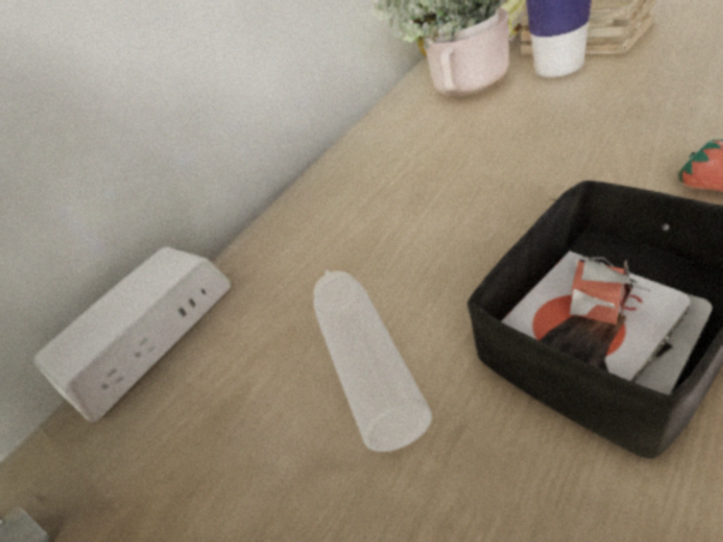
Please, the length of the clear squeeze bottle at pixel column 387, row 425?
[A] 244 millimetres
[B] 150 millimetres
[C] 397 millimetres
[D] 92 millimetres
B
Tell me the width of the clear squeeze bottle at pixel column 387, row 425 in the real world.
[A] 31 millimetres
[B] 49 millimetres
B
How much is the width of the white power outlet box?
[A] 195 millimetres
[B] 94 millimetres
[C] 46 millimetres
B
